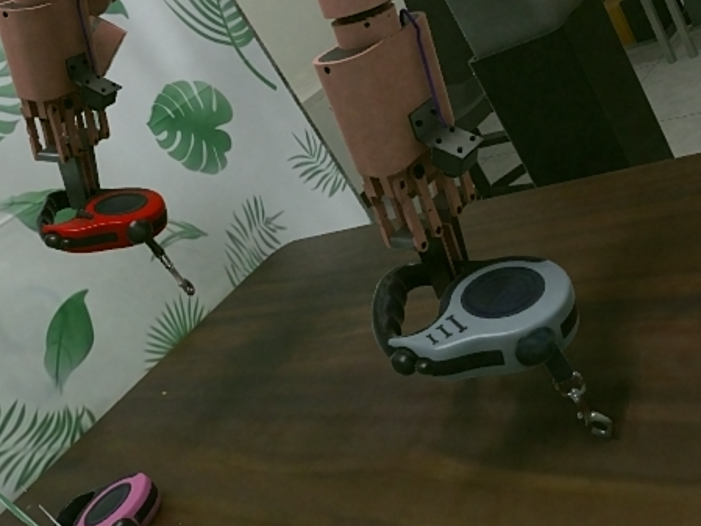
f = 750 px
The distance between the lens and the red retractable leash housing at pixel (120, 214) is 72 centimetres.
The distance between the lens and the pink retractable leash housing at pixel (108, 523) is 71 centimetres.
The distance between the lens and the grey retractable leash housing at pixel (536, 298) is 47 centimetres.
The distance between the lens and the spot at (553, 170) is 93 centimetres.
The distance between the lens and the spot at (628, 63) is 90 centimetres.
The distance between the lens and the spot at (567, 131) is 88 centimetres.
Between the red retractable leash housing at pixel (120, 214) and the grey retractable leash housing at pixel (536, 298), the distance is 41 centimetres.
